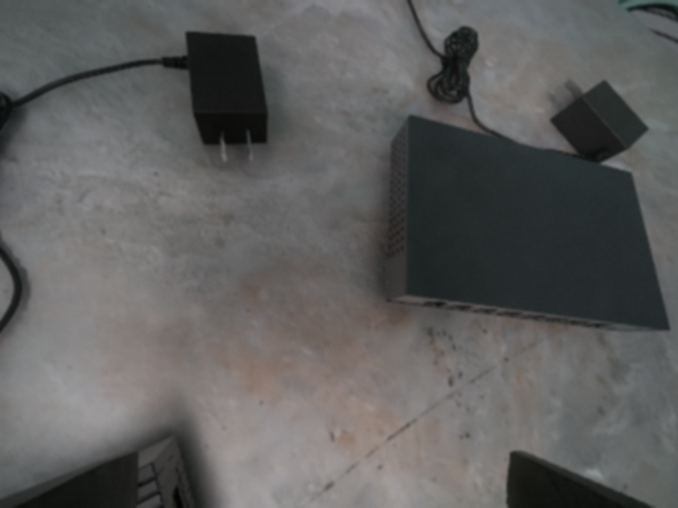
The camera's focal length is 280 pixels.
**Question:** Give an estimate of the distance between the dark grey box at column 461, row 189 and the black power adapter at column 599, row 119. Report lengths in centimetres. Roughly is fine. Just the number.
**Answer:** 14

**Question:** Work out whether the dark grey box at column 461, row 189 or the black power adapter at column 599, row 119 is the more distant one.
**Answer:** black power adapter

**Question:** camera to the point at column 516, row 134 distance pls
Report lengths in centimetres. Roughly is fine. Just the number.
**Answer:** 21

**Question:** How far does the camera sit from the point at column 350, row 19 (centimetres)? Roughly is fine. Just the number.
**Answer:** 20

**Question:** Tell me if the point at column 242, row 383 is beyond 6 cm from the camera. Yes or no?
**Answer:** yes

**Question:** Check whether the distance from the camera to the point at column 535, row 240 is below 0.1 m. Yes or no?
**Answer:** no

